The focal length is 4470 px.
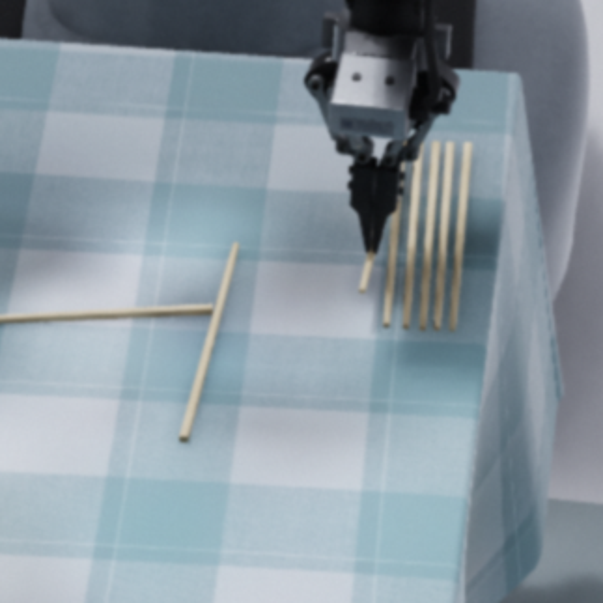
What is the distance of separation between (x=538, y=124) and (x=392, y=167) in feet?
1.828

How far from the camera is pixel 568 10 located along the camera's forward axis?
11.167 ft

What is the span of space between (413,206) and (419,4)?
198 millimetres

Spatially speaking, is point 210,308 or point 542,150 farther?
point 542,150

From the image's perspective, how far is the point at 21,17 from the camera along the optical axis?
3.330 metres

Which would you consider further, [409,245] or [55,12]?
[55,12]

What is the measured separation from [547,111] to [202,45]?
0.849 feet

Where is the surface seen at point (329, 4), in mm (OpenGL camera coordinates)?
(21, 217, -3270)

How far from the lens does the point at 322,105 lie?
8.912ft

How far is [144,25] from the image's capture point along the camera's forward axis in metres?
3.276

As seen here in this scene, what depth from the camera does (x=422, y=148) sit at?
2898mm

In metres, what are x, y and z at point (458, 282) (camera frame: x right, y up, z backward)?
(0.098, 0.012, -2.782)

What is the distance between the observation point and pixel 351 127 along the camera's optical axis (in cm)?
266.1

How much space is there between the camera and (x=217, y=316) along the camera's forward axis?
2752 mm

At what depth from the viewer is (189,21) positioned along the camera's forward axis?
3.271 m

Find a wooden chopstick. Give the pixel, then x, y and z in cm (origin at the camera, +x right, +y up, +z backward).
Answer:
[221, 307], at (-5.0, -0.3, -276.0)

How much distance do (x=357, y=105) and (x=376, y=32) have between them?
0.061 m
